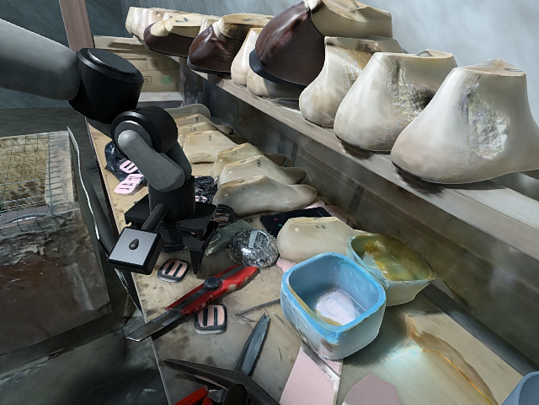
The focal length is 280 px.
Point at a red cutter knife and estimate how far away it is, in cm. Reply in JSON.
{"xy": [237, 272], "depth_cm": 41.6}
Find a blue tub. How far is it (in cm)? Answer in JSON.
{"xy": [344, 315], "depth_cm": 38.5}
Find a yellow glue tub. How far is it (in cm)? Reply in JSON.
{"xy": [388, 253], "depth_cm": 45.9}
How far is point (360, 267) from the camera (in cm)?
36.4
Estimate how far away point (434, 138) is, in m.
0.180
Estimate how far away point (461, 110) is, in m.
0.174
